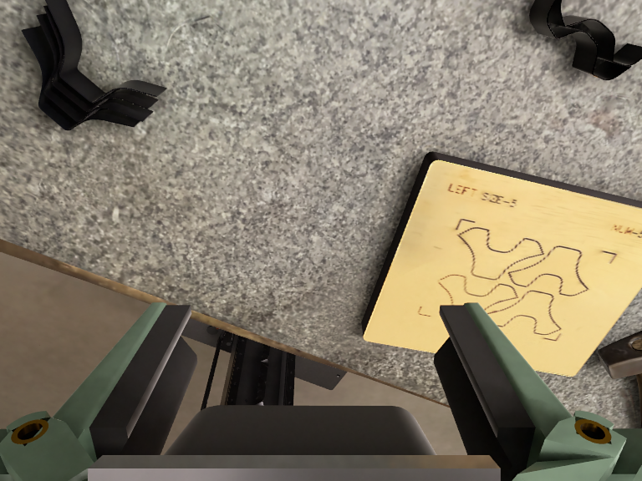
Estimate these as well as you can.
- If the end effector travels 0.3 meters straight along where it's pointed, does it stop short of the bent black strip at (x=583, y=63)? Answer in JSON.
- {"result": false}
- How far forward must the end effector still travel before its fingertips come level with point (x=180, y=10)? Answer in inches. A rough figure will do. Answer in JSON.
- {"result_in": 7}
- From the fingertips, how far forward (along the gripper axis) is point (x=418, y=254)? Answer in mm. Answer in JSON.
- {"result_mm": 177}
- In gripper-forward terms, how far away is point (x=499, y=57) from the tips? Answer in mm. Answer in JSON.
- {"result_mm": 175}
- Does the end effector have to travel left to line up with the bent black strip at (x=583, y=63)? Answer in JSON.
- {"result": false}
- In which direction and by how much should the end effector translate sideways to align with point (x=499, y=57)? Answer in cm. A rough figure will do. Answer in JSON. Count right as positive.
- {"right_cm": 11}
